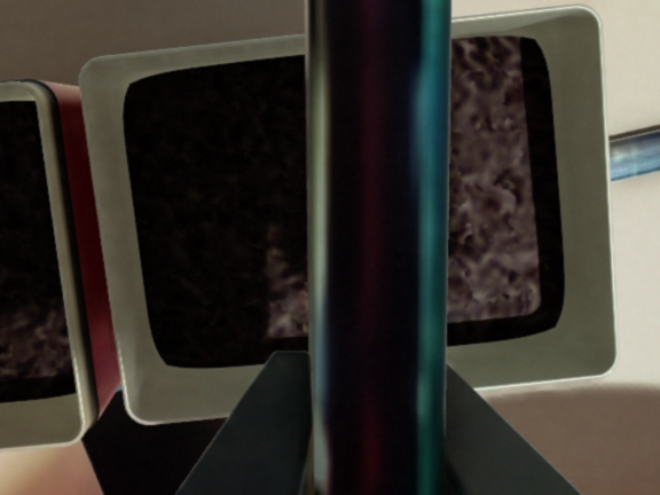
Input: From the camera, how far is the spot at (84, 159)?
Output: 22.4 cm.
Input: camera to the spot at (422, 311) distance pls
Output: 6.9 cm.
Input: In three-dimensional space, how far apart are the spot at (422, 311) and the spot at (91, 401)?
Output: 16.2 cm.
